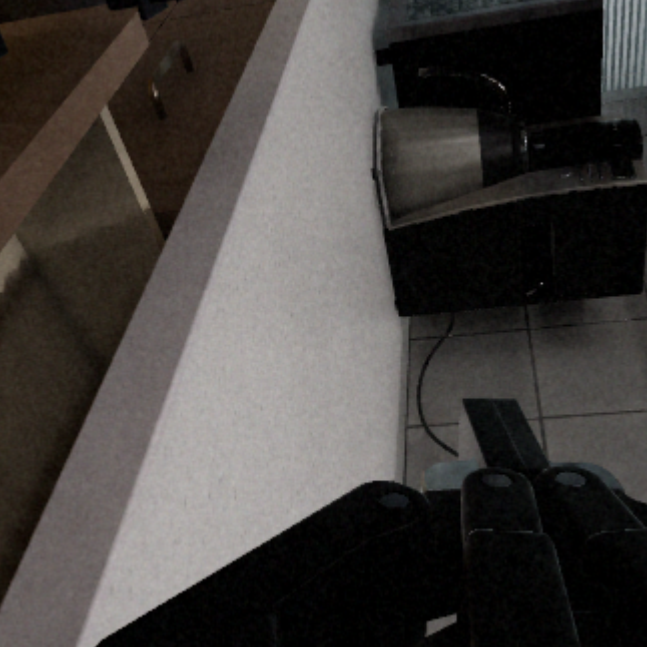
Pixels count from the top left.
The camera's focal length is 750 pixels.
Of pixel (323, 391) and pixel (165, 535), the one in front from the camera's view is pixel (165, 535).
The photo places pixel (391, 589) at a depth of 11.6 cm.
The Euclidean distance from pixel (391, 589) to pixel (323, 391) measures 50.9 cm.
The distance separating pixel (197, 613) and pixel (605, 287) is roughly 107.0 cm.
The offset in depth of pixel (605, 287) relative to pixel (197, 613) is 97.8 cm.
Seen from the camera, pixel (229, 641) lies at a depth of 8.7 cm.
